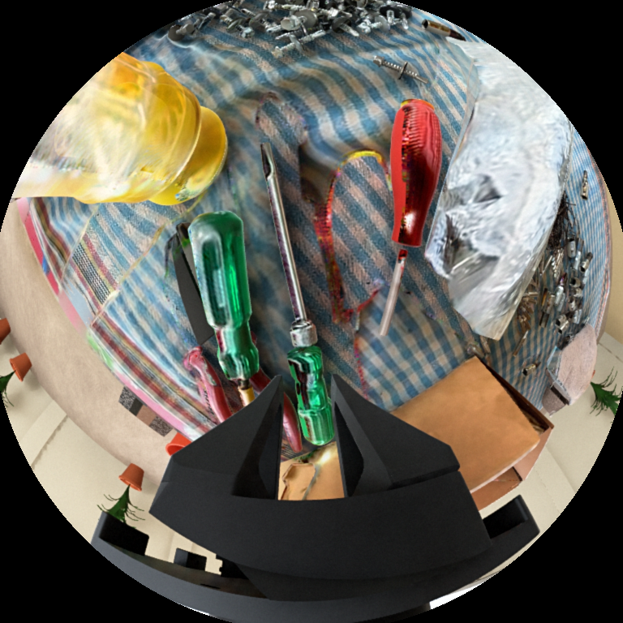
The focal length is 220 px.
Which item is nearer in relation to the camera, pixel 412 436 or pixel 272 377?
pixel 412 436

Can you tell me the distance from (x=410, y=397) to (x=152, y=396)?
8.39 inches

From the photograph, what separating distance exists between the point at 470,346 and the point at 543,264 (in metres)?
0.097

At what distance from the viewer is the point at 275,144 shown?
84 millimetres

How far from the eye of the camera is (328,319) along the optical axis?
4.82 inches

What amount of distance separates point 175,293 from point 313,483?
0.172 meters

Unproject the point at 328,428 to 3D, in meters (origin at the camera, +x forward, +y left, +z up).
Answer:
(0.132, -0.012, -0.077)

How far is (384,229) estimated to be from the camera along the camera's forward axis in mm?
103

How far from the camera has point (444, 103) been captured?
0.070 m

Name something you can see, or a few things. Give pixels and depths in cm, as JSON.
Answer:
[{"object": "green screwdriver", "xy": [314, 411], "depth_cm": 12.5}]

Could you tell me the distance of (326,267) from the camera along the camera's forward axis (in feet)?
0.363

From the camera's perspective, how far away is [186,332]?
0.123m

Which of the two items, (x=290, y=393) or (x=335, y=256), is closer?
(x=335, y=256)

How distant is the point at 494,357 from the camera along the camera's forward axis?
0.143m

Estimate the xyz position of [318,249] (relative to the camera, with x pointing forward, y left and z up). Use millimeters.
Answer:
(107, -3, 31)

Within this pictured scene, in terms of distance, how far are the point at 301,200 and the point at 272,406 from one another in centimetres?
9.2

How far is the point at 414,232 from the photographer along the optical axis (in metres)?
0.087

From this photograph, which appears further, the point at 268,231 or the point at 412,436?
the point at 268,231
